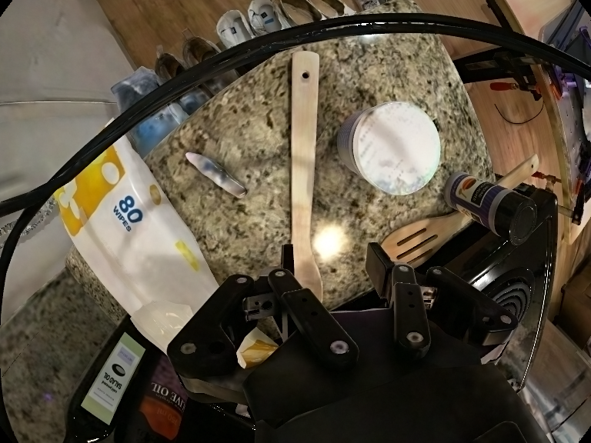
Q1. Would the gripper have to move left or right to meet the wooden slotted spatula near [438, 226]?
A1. Right.

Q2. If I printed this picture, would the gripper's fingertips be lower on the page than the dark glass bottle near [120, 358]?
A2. No.

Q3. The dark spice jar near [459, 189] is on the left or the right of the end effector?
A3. Right.

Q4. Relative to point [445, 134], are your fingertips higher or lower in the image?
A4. Lower.

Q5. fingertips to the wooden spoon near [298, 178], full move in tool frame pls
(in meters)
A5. Left: 0.018m, up: 0.041m, forward: 0.081m.

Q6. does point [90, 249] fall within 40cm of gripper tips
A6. Yes.

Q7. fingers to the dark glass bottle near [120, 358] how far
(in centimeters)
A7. 29.4cm.

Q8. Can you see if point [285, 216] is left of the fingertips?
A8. Yes.

